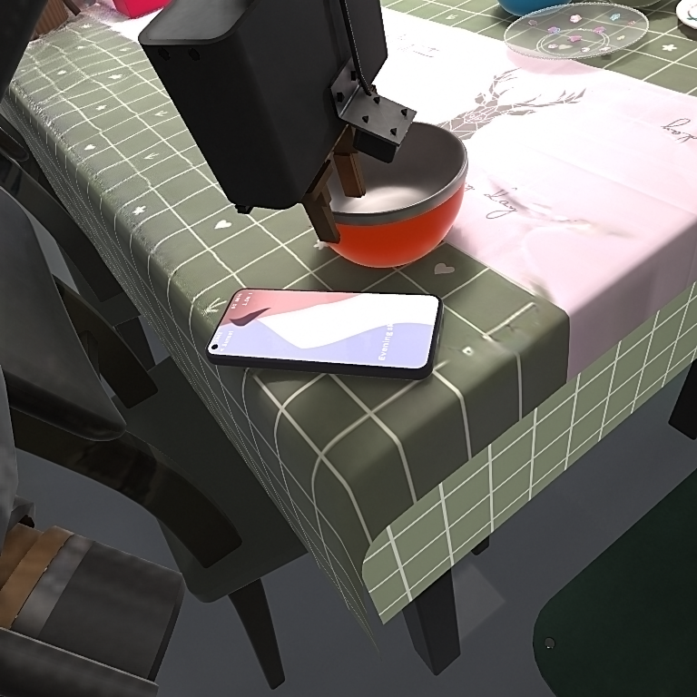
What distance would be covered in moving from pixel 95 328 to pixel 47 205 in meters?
0.264

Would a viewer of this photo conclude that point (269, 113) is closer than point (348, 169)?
Yes

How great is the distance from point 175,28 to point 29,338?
286 mm

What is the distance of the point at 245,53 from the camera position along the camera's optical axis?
22.5 centimetres

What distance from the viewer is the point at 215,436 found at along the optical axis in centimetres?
73.3

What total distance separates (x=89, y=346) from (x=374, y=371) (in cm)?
45.0

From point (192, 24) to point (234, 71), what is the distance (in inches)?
1.03

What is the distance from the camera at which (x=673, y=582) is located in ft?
2.294

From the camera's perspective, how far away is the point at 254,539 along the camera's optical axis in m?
0.630

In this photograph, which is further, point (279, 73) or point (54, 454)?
point (54, 454)

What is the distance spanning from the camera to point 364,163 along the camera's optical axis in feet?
1.518

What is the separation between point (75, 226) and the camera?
872mm

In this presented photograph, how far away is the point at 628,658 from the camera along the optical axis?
0.655 metres

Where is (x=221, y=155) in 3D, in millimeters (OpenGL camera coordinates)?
(-59, 90, -268)

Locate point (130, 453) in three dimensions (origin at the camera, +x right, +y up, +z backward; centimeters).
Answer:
(-17.6, -8.5, -46.3)

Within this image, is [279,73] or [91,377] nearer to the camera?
[279,73]

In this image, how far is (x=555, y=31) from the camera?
0.645m
